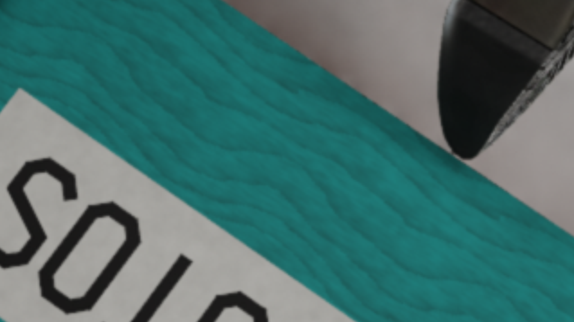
camera-to-point x=511, y=146 distance: 55 centimetres
depth of point x=448, y=178: 47 centimetres
camera depth of point x=448, y=229: 47 centimetres
point x=220, y=270 depth (from camera): 47 centimetres
range to point x=450, y=90: 45 centimetres
point x=252, y=26 depth value: 49 centimetres
point x=501, y=4 camera range: 43 centimetres
